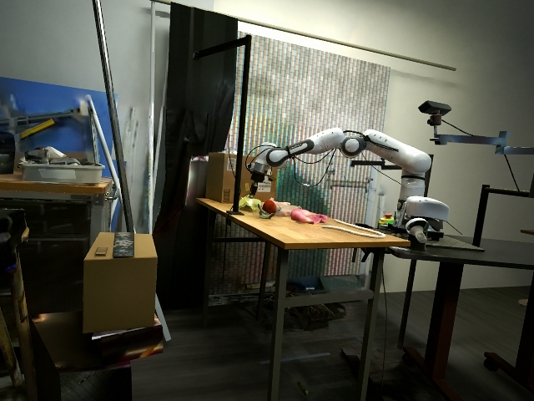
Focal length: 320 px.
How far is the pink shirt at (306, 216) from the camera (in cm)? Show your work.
True size: about 18.1 cm
Endpoints: (291, 213), (327, 221)
Apparent size = sqrt((327 - 291)^2 + (221 - 213)^2) = 37 px
Depth = focal length * true size / apparent size = 320 * 18.1 / 37 = 156.5 cm
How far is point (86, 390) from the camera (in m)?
1.006
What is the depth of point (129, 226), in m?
1.843
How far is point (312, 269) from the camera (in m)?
2.894
